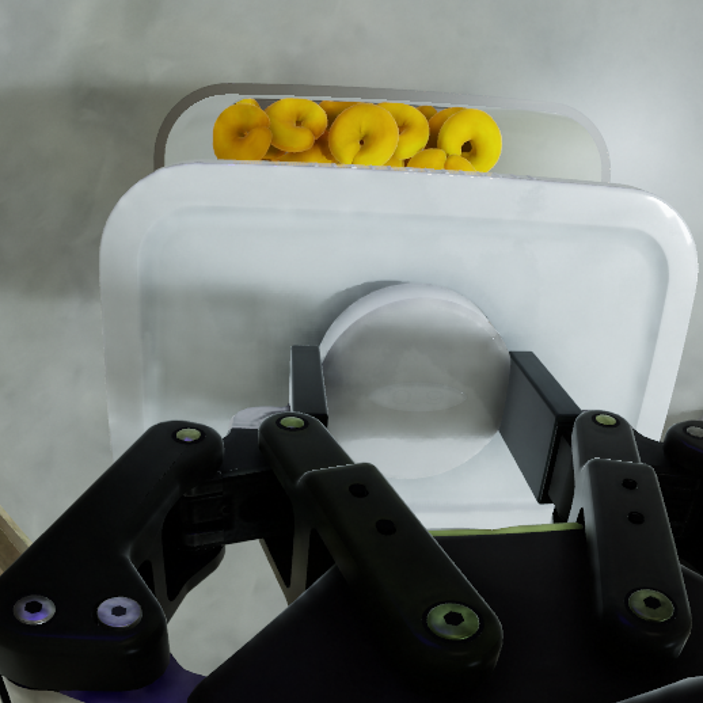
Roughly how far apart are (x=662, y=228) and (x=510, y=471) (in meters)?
0.080

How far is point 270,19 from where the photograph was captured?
0.330 metres

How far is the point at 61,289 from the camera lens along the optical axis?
37.7 centimetres

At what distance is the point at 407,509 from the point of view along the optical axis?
9.2 cm

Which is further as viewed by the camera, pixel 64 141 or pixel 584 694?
pixel 64 141

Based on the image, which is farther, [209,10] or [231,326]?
[209,10]

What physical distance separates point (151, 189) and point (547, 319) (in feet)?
0.346

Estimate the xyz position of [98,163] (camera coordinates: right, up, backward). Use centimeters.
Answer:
(-14.0, 10.3, -35.1)

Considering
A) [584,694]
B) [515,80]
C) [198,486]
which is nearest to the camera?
[584,694]

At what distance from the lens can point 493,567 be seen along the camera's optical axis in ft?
0.298

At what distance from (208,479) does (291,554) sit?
2.2 centimetres

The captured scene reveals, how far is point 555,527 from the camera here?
10.1cm

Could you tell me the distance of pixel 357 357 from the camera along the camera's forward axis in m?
0.162

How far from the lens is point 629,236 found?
16.8 cm

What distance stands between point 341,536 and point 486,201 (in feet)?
0.330

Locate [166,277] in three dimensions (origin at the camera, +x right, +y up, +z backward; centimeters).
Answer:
(-4.6, 1.8, -16.4)

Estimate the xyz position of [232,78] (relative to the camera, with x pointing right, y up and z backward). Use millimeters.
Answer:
(-62, 145, -341)

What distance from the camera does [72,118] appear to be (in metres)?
0.340

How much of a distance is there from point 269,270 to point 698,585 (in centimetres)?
11.8

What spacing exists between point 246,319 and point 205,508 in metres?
0.065

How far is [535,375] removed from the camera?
6.10 inches

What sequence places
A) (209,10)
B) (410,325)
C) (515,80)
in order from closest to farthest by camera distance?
1. (410,325)
2. (209,10)
3. (515,80)

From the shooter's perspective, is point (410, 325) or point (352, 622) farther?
point (410, 325)
